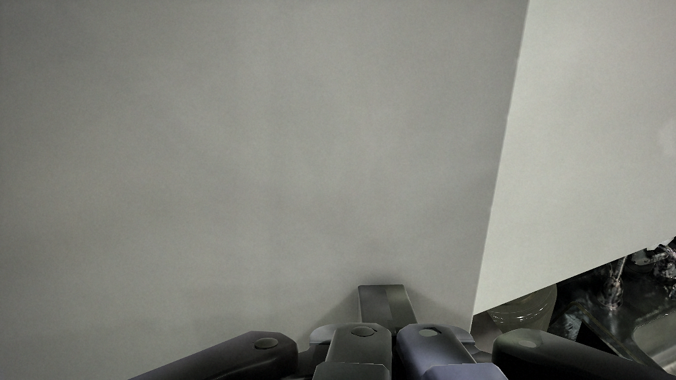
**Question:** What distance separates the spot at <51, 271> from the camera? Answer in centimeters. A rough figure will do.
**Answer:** 15cm

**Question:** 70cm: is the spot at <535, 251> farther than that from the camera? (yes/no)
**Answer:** No

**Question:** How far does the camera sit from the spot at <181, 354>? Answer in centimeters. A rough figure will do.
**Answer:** 17cm

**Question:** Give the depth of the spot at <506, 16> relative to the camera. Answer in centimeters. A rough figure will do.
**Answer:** 12cm

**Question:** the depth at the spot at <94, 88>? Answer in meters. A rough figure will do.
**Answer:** 0.13m

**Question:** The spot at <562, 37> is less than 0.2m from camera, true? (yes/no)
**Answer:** No

